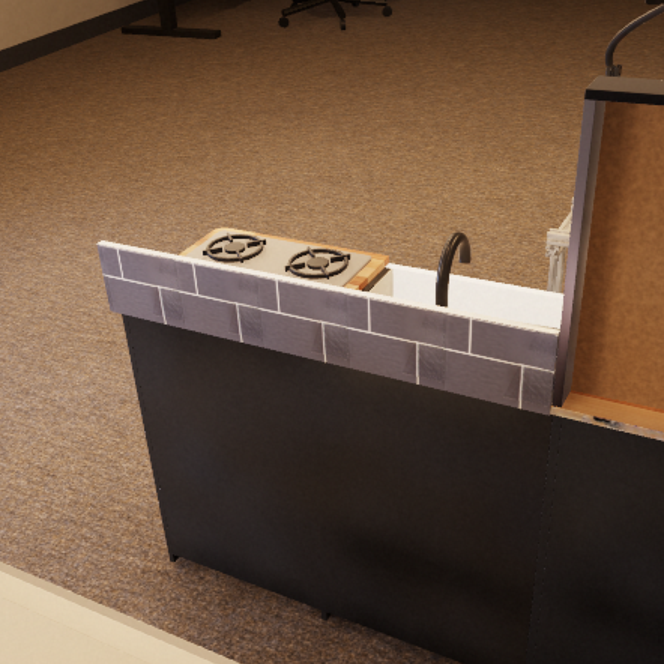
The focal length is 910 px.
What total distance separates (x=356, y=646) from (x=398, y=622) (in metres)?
0.089

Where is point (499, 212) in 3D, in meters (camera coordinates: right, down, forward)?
(0.511, -0.364, 2.840)

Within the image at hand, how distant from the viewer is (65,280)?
2587 mm

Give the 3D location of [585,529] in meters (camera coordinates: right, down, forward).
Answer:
(0.312, 0.245, 1.130)

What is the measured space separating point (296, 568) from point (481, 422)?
47.3 cm

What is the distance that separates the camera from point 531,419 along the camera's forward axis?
1089mm

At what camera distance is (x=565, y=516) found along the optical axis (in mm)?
1134

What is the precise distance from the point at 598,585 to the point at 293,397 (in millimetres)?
466

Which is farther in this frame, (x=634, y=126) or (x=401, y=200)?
(x=401, y=200)

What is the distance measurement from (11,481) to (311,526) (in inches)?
29.98

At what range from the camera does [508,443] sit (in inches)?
44.16

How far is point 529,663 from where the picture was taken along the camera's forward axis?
4.231ft

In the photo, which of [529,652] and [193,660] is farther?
[529,652]

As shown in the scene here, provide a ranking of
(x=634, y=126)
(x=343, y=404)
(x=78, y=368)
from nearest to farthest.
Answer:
(x=634, y=126)
(x=343, y=404)
(x=78, y=368)

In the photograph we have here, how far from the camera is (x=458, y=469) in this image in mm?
1178

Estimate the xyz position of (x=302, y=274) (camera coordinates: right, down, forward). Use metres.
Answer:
(-0.044, -0.085, 1.349)

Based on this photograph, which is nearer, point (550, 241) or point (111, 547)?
point (550, 241)

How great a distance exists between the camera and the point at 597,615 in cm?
118.7

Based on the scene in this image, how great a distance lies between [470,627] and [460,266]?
54.25 inches

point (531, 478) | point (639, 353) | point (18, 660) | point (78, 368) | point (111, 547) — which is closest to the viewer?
point (18, 660)

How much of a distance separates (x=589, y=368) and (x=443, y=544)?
1.150ft

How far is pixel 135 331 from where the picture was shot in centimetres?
134.2

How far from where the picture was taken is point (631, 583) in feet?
3.728
